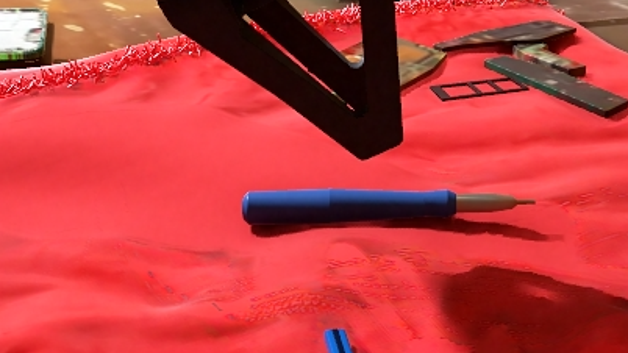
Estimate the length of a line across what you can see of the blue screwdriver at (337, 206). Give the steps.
Actual size ~ 9.3 cm
Opposite edges: (242, 206), (515, 206)
Apparent size = 515 - 242 = 273 px
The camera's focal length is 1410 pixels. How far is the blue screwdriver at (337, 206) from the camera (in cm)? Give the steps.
Distance from the camera = focal length * actual size / apparent size = 1410 * 9.3 / 273 = 48.0 cm
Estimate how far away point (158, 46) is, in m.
0.595
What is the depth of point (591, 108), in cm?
57.1
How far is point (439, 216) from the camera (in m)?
0.481
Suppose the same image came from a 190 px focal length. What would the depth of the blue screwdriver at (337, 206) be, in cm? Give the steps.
Distance from the camera = focal length * actual size / apparent size = 190 * 9.3 / 273 = 6.5 cm
